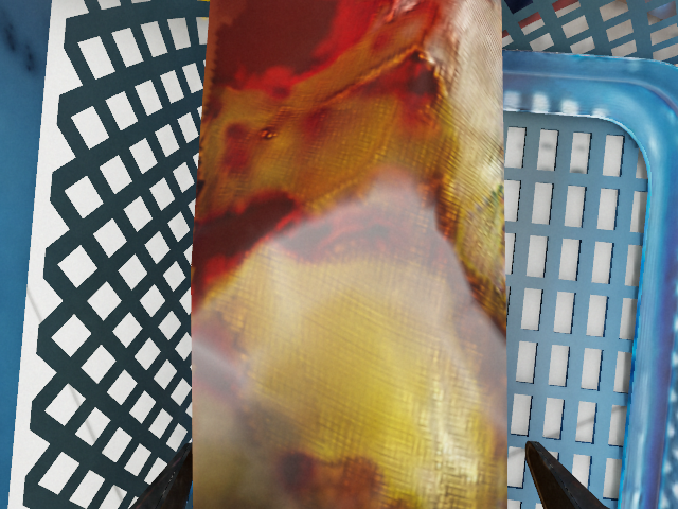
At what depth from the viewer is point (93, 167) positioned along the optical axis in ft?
0.51

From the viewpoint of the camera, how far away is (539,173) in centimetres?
24.0

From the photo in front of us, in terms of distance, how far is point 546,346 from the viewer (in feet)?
0.79

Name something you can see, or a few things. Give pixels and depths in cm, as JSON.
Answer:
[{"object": "blue plastic basket", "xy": [574, 89], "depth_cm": 23.4}]

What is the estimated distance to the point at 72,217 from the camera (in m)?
0.15

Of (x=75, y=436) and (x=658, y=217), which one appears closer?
(x=75, y=436)

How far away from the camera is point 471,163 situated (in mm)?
127

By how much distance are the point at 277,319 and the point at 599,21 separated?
192mm

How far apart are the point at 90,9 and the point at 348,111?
0.300ft

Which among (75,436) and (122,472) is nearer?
(75,436)

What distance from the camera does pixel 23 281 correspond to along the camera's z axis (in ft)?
0.45

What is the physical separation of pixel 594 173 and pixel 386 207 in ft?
0.55

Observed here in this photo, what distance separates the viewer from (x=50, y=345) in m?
0.14

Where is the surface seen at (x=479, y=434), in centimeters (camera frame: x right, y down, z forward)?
(3.7, 4.7, 12.3)

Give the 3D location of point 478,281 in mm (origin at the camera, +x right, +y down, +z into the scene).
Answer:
(36, 7, 122)

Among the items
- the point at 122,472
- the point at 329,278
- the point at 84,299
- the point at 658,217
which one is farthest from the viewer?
the point at 658,217

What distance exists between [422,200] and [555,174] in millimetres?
150

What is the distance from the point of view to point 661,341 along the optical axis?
0.23 meters
